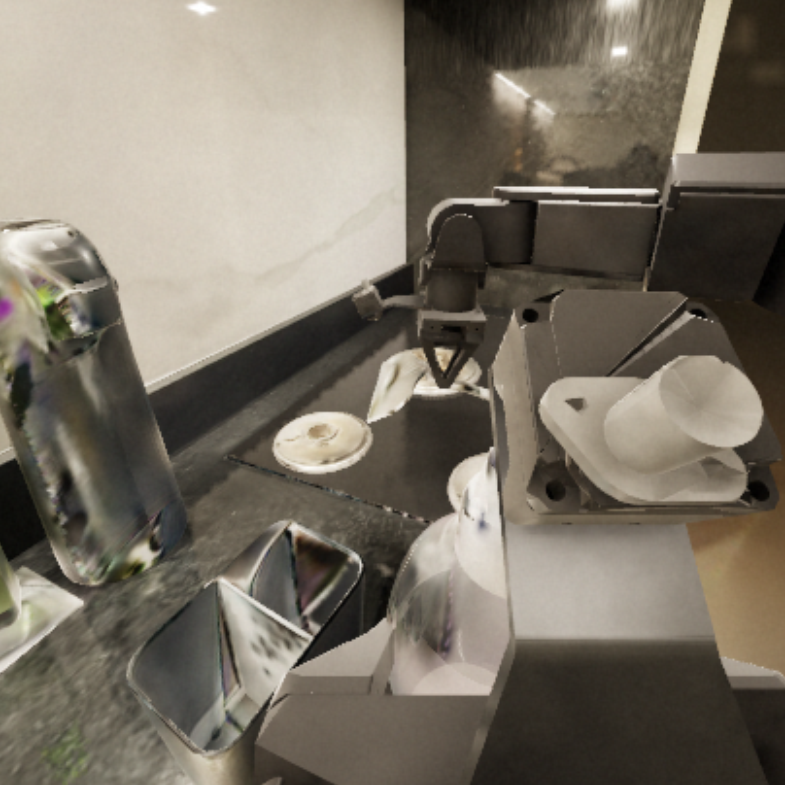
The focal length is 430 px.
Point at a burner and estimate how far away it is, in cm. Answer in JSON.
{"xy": [302, 445], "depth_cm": 56.8}
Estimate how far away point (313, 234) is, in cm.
81.6
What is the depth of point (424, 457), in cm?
56.2
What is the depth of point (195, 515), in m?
0.477
